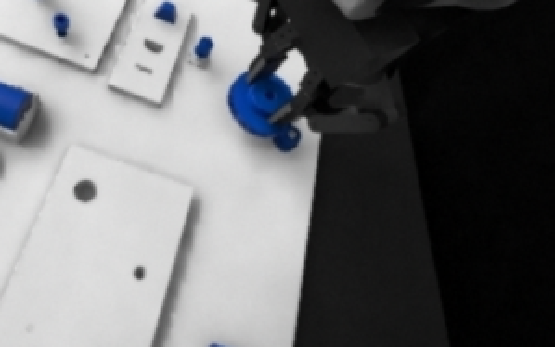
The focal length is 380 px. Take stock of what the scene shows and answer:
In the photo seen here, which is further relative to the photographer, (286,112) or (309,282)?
(309,282)

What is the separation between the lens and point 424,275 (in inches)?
16.35

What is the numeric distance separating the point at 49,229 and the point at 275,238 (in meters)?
0.185

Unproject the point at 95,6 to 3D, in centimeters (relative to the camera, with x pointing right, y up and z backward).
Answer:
(-16.9, 15.6, -30.6)

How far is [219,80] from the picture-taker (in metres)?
0.359

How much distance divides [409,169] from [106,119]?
31.5 cm

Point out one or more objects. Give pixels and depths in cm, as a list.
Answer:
- large blue gear (260, 106): 31.6 cm
- thick blue cylinder (8, 108): 22.9 cm
- white task board (188, 203): 29.8 cm

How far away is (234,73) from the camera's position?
369 mm

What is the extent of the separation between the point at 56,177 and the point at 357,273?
274 mm

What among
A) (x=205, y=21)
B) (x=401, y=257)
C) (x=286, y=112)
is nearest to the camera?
(x=286, y=112)

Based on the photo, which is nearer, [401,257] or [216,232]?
[216,232]

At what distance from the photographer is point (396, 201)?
0.426 metres

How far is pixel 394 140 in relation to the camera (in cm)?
45.0

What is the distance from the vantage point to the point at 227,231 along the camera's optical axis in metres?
0.323

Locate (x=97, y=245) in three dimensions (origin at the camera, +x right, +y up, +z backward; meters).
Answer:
(-0.132, -0.053, -0.257)

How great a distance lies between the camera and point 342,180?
1.321 feet

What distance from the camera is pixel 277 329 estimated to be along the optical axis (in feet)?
1.059

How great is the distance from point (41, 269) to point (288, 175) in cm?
22.2
